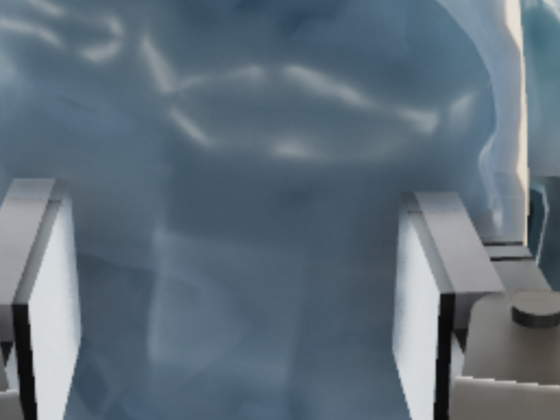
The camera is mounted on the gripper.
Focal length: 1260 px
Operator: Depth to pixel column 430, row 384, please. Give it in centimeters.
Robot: The camera is 12.9 cm from pixel column 430, row 384.
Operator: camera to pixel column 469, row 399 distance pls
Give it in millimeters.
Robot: Somewhere near 93 mm.
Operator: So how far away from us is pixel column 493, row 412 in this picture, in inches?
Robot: Close to 3.6 in.
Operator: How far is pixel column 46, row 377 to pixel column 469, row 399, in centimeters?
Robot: It's about 5.5 cm.
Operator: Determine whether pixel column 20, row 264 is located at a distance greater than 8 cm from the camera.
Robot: Yes.
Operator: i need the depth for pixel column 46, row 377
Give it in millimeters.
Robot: Somewhere near 132 mm.
